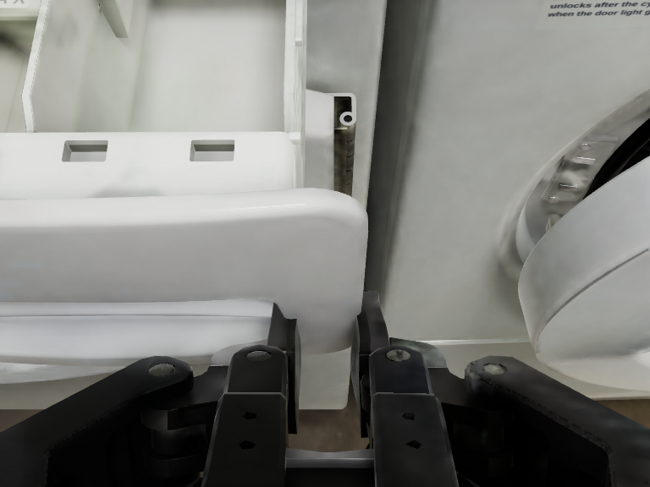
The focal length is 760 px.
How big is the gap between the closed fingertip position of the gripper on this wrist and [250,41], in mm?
93

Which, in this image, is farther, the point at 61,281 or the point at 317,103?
the point at 317,103

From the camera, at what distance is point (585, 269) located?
37.4 cm

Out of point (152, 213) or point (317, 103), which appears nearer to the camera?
point (152, 213)

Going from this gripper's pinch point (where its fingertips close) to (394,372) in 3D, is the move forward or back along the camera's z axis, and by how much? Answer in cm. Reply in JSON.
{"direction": "back", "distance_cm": 5.3}

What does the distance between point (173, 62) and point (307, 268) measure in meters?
0.106

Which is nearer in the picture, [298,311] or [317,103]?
[298,311]

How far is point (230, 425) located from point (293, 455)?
12mm

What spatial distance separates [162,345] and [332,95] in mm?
163

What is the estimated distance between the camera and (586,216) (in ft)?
1.226

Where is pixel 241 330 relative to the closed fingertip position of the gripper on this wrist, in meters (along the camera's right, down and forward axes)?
(-0.023, 0.001, 0.002)

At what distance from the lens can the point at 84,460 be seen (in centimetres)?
13.0

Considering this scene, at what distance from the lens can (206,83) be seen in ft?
0.737

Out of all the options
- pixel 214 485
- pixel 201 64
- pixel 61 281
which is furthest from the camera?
pixel 201 64

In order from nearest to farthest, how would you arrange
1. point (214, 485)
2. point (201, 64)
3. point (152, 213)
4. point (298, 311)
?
point (214, 485) < point (152, 213) < point (298, 311) < point (201, 64)

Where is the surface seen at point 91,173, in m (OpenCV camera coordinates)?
(-0.046, -0.014, 0.148)

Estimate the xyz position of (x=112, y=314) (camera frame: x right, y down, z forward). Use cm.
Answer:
(-5.7, 1.9, 20.3)

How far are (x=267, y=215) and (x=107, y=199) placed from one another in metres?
0.028

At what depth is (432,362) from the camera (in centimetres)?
16.5

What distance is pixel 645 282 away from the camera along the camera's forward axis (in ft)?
1.226

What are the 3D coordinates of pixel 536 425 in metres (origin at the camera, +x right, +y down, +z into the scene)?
(0.038, 0.033, 0.137)

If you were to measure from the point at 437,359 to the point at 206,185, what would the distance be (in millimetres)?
63

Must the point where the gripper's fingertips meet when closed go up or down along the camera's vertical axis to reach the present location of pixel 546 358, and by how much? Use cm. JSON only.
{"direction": "down", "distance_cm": 5.2}

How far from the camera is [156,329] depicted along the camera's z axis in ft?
0.669

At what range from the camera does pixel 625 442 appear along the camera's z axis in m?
0.125

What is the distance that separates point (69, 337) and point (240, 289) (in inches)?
2.78

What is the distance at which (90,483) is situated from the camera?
0.132m
